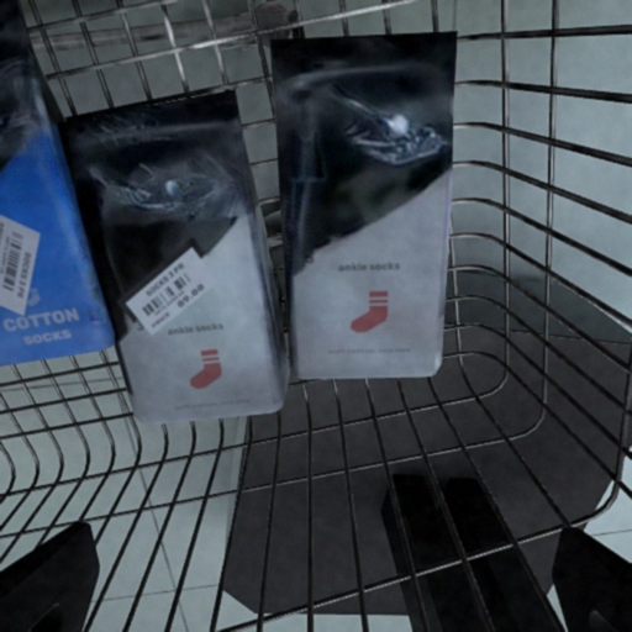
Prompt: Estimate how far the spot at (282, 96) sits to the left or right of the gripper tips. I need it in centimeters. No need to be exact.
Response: 2 cm to the left

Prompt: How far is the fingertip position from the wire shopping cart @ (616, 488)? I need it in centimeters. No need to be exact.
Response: 21 cm

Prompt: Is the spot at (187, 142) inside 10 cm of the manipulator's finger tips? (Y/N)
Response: N

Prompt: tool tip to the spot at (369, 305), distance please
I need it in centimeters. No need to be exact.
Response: 20 cm

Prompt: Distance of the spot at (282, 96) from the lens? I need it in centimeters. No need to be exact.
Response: 27 cm

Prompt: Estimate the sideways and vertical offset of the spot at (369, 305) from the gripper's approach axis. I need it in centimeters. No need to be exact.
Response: 3 cm to the right; 2 cm down

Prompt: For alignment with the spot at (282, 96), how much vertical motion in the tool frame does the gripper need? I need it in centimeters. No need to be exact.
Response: 9 cm up

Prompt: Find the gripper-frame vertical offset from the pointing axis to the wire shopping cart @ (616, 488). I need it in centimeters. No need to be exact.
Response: 9 cm down

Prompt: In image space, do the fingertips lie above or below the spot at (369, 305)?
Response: below

